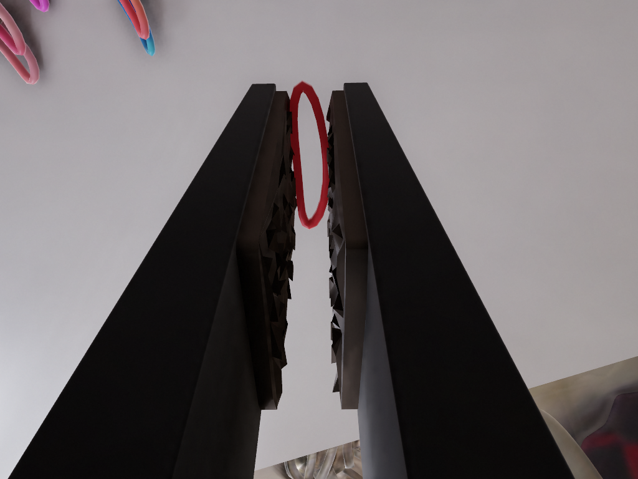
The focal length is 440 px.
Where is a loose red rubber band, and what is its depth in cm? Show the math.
Pixel: (297, 171)
Opposite edges: (303, 80), (317, 224)
Span in pixels = sqrt((317 - 303)^2 + (224 - 80)^2) = 145 px
True span: about 2.7 cm
Distance = focal length * true span / span in pixels = 440 * 2.7 / 145 = 8.2 cm
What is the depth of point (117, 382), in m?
0.026
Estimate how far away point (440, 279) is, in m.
0.033
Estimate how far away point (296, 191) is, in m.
0.081
